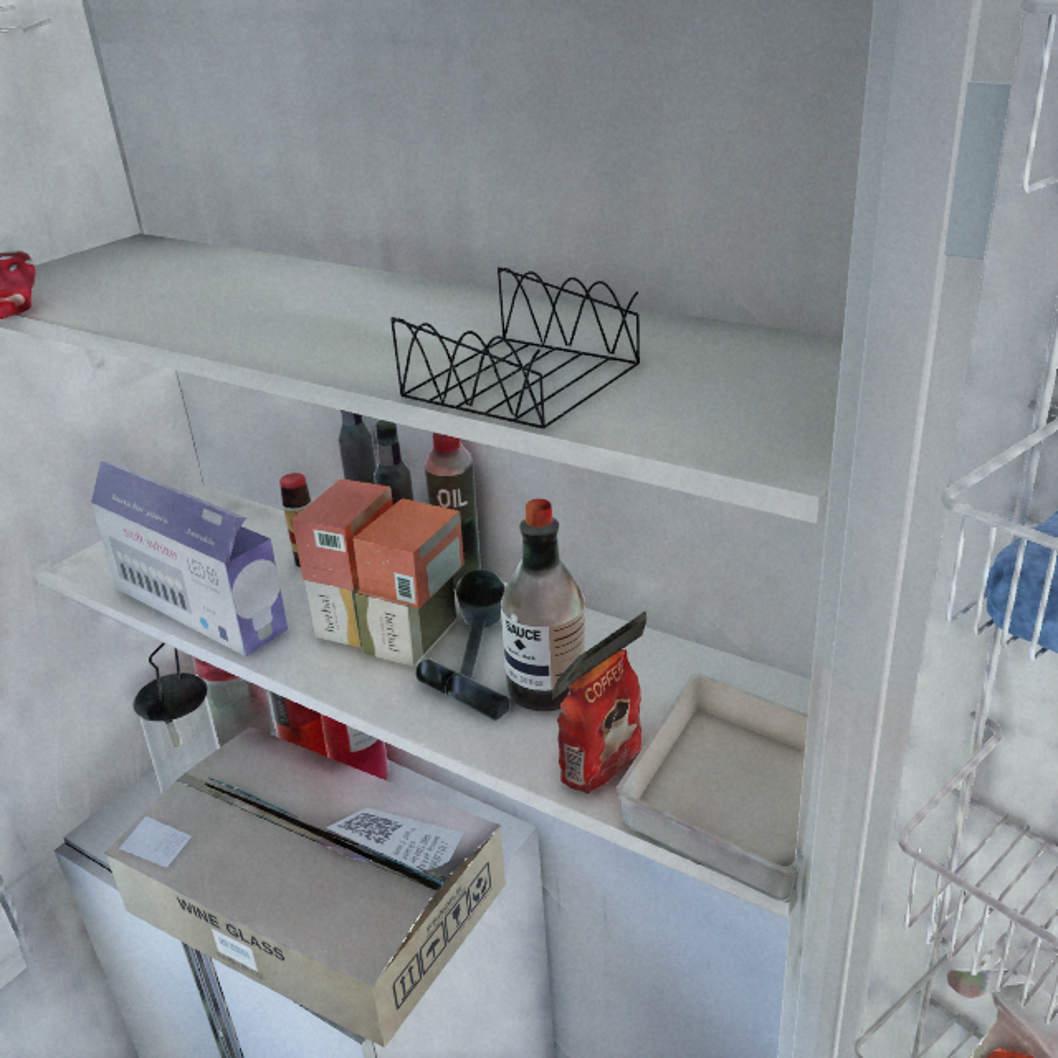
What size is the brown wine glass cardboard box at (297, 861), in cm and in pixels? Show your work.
True size ≈ 46.2 cm
Opposite edges: (163, 793), (459, 945)
Size in pixels = sqrt((459 - 163)^2 + (945 - 793)^2) = 333 px
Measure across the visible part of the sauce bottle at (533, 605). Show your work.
True size ≈ 8.6 cm
Opposite edges: (501, 605), (584, 605)
Size in pixels = 584 - 501 = 83 px
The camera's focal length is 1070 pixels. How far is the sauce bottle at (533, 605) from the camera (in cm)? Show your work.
Depth = focal length * true size / size in pixels = 1070 * 8.6 / 83 = 110.9 cm
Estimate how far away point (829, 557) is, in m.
0.745
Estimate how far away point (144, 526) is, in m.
1.278
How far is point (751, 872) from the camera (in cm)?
90.6
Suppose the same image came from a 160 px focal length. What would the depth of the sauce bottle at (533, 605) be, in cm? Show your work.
Depth = focal length * true size / size in pixels = 160 * 8.6 / 83 = 16.6 cm
